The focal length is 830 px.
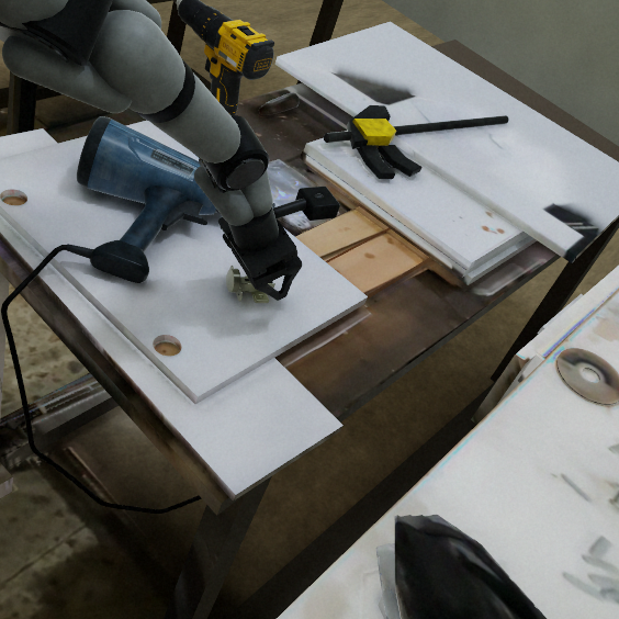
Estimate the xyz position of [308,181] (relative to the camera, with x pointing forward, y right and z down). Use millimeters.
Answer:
(1401, -1, -216)

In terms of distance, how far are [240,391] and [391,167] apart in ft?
1.863

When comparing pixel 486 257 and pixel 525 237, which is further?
pixel 525 237

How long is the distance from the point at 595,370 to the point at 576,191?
25.83 inches

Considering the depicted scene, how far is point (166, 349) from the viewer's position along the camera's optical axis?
40.29 inches

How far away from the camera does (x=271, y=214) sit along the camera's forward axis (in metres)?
0.988

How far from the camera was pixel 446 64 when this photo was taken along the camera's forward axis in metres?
1.747

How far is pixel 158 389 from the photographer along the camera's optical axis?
0.981 metres

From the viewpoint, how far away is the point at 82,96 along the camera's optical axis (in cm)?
68.2

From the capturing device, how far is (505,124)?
1623mm

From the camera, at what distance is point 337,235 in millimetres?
1308

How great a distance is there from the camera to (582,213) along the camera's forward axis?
4.783 ft

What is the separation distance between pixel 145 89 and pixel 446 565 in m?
0.456

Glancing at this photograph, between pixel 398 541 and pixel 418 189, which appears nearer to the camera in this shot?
pixel 398 541

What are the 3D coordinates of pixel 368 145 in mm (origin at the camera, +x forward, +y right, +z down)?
(1401, 99, -278)

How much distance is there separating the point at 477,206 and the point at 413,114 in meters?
0.250

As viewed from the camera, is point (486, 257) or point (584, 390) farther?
point (486, 257)
